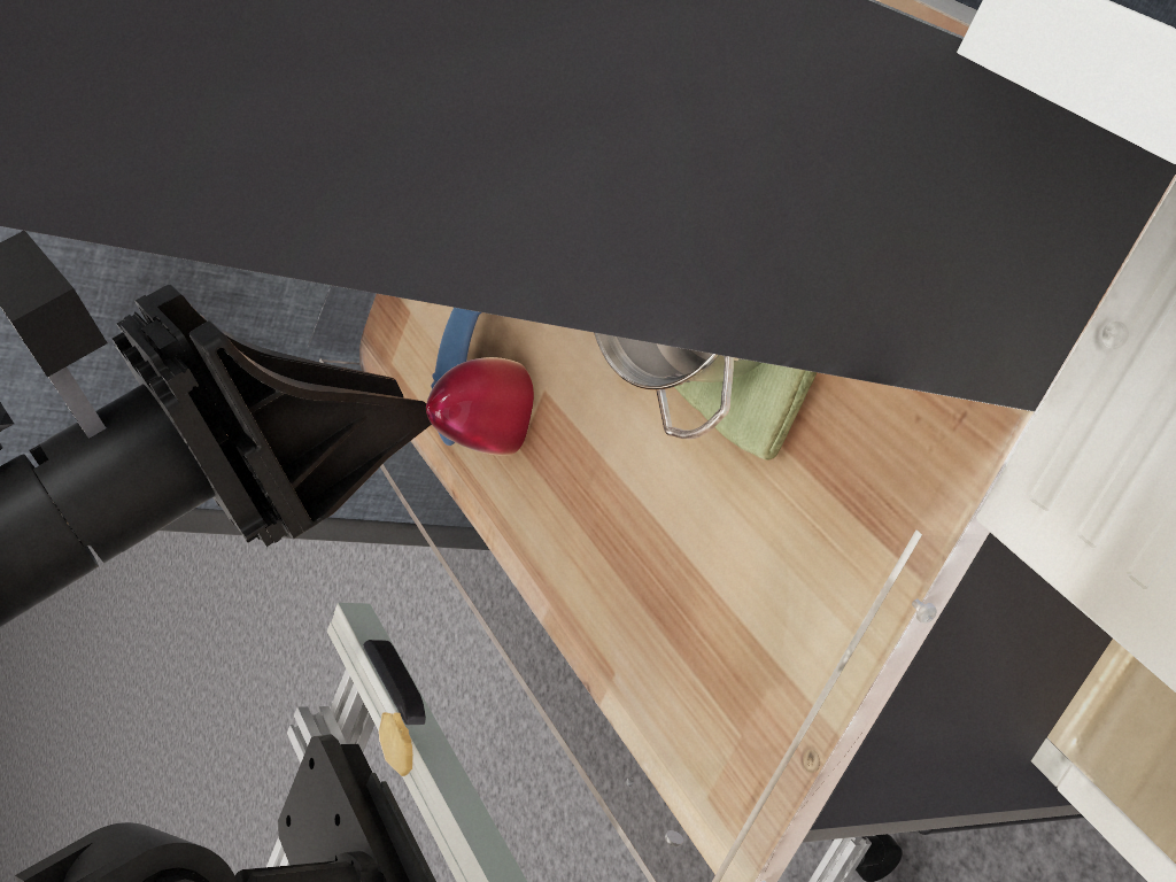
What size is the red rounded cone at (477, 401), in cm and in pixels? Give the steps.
Actual size ≈ 4.5 cm
Edges: (432, 390), (530, 414)
Apparent size = √((530 - 432)² + (414 - 390)²) = 101 px
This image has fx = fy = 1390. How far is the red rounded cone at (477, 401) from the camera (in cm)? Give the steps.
Distance from the camera = focal length · actual size / apparent size = 1390 · 4.5 / 101 = 61.9 cm
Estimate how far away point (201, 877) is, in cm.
57.9
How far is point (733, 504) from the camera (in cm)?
50.5
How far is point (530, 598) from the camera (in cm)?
60.5
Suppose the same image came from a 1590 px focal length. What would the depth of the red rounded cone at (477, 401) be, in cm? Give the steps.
Distance from the camera = focal length · actual size / apparent size = 1590 · 4.5 / 101 = 70.8 cm
